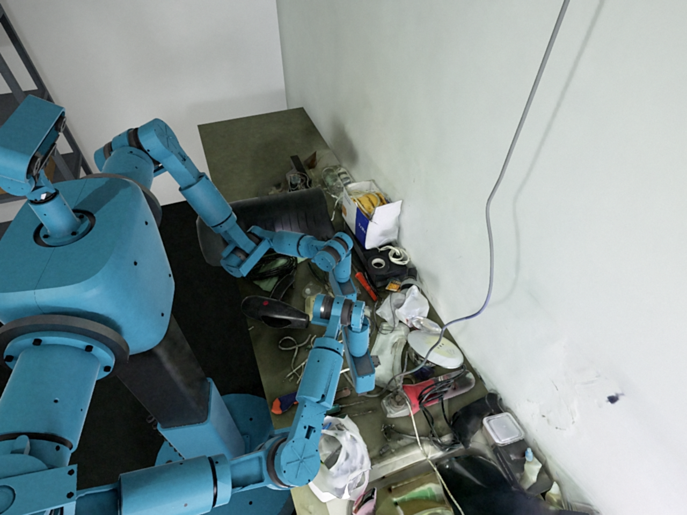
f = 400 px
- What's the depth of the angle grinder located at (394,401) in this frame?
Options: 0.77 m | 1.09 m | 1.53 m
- 1.09 m
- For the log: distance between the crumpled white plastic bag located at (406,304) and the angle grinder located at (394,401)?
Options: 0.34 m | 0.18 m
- 0.34 m
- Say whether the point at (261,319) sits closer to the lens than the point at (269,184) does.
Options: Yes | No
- Yes
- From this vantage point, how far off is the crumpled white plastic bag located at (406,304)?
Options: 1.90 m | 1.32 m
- 1.32 m
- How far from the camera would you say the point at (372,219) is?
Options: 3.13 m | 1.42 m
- 1.42 m
